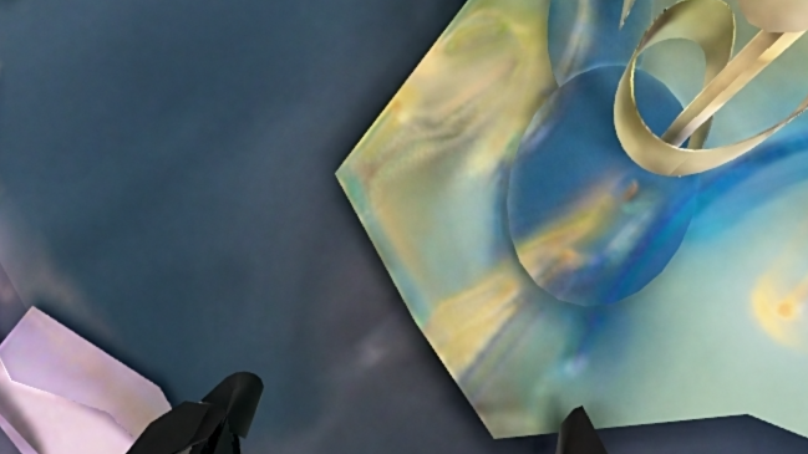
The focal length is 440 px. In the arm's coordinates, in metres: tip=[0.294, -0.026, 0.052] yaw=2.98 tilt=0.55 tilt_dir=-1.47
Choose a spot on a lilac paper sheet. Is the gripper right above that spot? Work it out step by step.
Lilac paper sheet: pixel (24, 382)
Spot straight below the gripper: (411, 405)
Gap right in the image ≈ -0.131 m
Gap up in the image ≈ 0.002 m
Image right, in the arm's axes = (cos(yaw), sin(yaw)) = (cos(2.98), sin(2.98)) = (-0.987, 0.161)
Image up, in the arm's axes = (-sin(yaw), cos(yaw)) = (-0.161, -0.987)
Move = gap right * image right + gap up * image up = -0.131 * (-0.987, 0.161) + 0.002 * (-0.161, -0.987) = (0.129, -0.023) m
New position = tip + move = (0.294, -0.026) + (0.129, -0.023) = (0.423, -0.049) m
Length of the move = sqrt(0.129^2 + (-0.023)^2) = 0.131 m
Lined up (within 0.02 m)? 0.131 >= 0.02, so no
